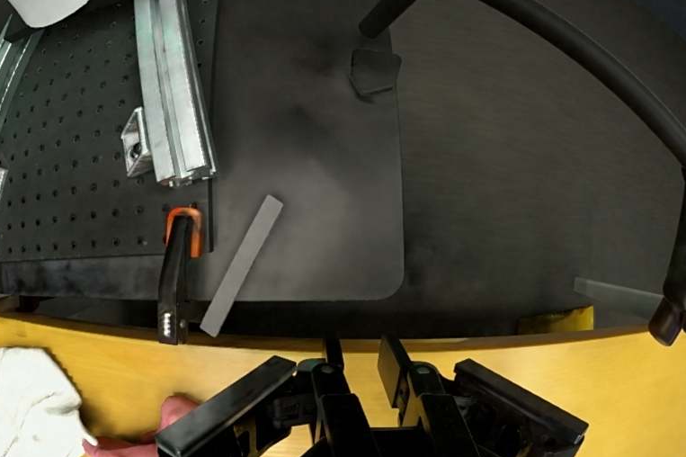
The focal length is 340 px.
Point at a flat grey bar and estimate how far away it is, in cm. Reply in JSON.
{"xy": [221, 296], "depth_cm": 26.4}
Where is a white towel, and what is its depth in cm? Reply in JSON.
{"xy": [21, 456], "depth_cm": 29.5}
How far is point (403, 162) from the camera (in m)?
0.975
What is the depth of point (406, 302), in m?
1.014
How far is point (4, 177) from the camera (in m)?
0.254
